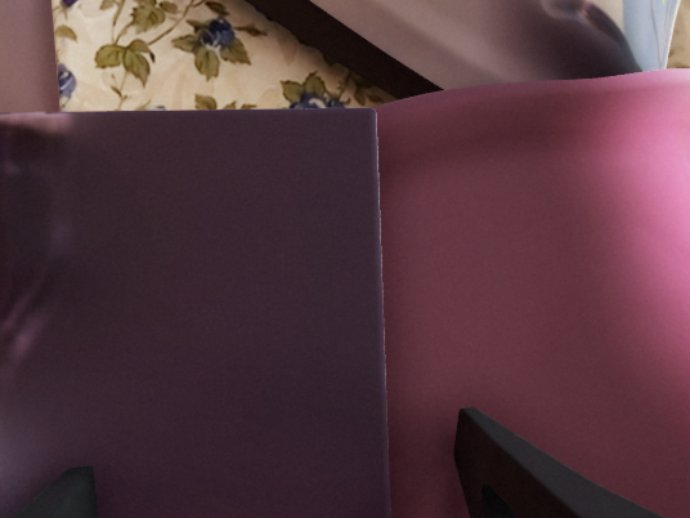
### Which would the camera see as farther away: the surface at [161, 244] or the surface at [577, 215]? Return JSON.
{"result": "surface at [577, 215]"}

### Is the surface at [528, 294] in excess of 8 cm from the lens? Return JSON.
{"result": true}

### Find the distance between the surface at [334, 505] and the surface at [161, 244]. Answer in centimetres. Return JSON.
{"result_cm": 5.5}

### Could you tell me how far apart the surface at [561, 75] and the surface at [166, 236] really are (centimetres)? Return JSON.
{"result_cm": 15.0}

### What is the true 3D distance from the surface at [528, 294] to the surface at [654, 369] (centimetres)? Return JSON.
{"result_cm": 3.5}

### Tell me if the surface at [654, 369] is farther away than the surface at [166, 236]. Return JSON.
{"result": true}

